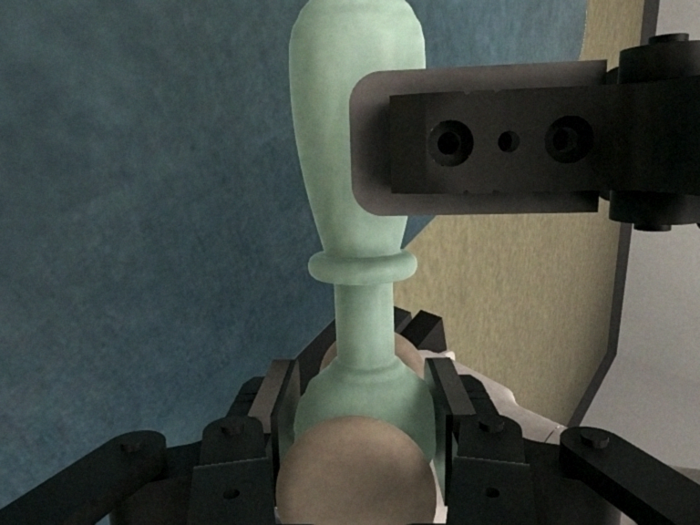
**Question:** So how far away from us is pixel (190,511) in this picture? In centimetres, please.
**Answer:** 7.9

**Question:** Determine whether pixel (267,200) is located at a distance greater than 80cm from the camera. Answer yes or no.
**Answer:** No

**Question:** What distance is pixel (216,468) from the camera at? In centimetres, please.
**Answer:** 9.0

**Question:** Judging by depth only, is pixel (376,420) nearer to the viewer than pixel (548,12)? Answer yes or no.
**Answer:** Yes

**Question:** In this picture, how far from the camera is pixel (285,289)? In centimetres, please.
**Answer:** 38.6

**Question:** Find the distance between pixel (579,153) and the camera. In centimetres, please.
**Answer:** 7.8

